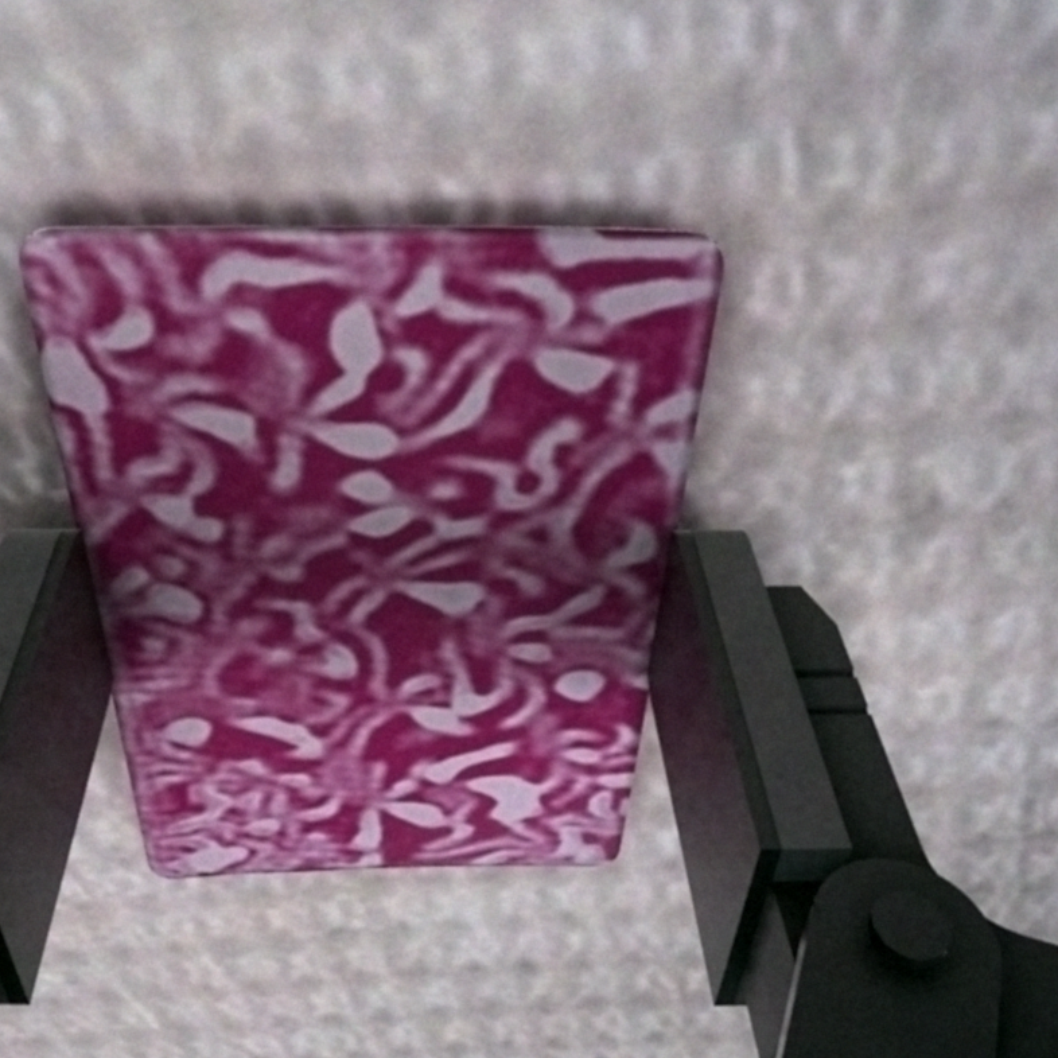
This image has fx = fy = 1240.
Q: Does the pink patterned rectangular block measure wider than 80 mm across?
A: nope
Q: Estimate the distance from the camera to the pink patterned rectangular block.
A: roughly 119 mm
